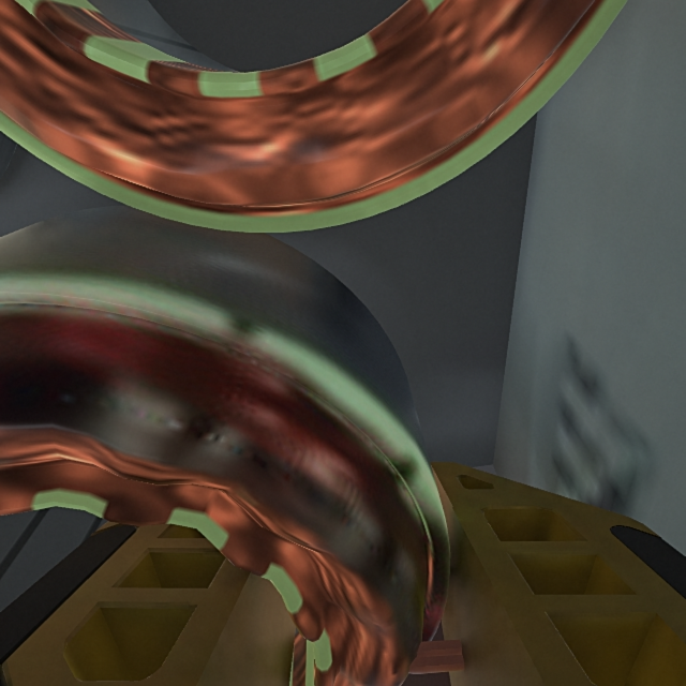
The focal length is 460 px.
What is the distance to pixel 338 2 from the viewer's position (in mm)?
100

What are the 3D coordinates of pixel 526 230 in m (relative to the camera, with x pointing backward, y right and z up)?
(-0.119, 0.047, 0.029)

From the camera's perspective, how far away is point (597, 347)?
0.278 feet

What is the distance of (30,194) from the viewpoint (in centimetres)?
12.1

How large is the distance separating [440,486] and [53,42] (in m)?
0.085

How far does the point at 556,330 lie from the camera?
103 mm

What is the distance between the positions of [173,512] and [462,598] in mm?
43

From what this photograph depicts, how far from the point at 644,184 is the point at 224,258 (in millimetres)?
64

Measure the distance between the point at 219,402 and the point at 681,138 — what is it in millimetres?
68

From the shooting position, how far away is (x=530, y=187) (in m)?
0.115

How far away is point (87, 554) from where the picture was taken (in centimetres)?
6.0

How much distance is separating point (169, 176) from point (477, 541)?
63 millimetres

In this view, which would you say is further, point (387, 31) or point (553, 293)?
point (553, 293)

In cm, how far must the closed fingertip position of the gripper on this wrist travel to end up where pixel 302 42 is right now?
9.8

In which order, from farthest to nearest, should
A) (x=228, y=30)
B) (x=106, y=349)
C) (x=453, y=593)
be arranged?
(x=228, y=30)
(x=453, y=593)
(x=106, y=349)

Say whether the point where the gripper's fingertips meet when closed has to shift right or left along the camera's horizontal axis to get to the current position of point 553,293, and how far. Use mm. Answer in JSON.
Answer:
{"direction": "right", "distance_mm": 43}

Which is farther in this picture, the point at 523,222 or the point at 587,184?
the point at 523,222

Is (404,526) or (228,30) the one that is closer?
(404,526)

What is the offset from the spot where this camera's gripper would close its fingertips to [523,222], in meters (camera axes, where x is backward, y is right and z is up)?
(-0.025, 0.043, 0.060)

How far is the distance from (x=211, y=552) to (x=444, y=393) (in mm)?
101

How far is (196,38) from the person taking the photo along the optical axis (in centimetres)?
10.4

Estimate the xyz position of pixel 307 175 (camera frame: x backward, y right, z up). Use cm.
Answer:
(-6.0, -0.5, 2.2)

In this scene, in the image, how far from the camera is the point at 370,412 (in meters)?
0.060

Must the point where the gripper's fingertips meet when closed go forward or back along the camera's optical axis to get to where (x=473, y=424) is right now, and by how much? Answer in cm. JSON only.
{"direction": "forward", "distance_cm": 5.7}

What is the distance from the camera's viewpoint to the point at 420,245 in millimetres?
125

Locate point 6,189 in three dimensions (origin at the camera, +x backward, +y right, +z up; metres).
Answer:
(-0.121, -0.088, 0.040)

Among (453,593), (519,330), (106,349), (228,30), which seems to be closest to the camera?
(106,349)
